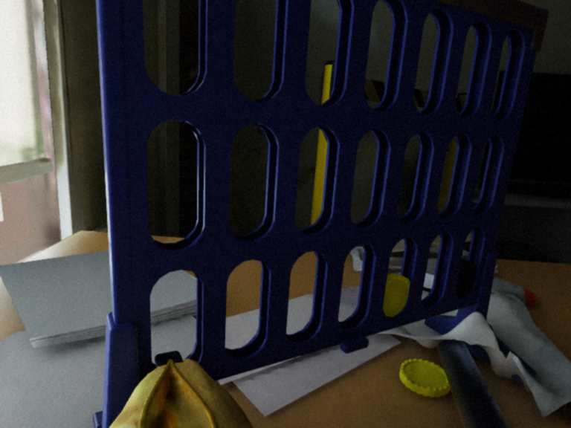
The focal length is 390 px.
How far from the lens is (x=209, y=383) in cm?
16.3

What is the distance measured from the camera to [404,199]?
209.2 cm

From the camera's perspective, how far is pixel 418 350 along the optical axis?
30.7 cm

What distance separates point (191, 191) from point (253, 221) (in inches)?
29.96

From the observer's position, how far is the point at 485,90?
23.5 centimetres

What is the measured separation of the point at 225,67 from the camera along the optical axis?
0.155 meters

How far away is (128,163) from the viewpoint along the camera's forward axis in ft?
0.480

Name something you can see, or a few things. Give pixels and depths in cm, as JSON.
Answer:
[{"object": "yellow disc", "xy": [437, 382], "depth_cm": 26.3}]

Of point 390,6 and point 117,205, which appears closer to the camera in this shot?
point 117,205

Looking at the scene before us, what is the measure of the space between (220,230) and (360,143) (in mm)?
1940

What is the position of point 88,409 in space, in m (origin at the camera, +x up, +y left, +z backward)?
(-0.108, 0.109, -0.216)

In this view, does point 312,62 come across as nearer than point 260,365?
No

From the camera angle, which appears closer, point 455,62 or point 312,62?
point 455,62

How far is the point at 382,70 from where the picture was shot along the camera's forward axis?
194.1 cm

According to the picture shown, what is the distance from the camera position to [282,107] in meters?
0.172

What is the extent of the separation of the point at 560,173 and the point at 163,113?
6.779ft

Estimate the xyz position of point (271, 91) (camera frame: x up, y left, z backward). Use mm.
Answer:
(56, 7, -176)
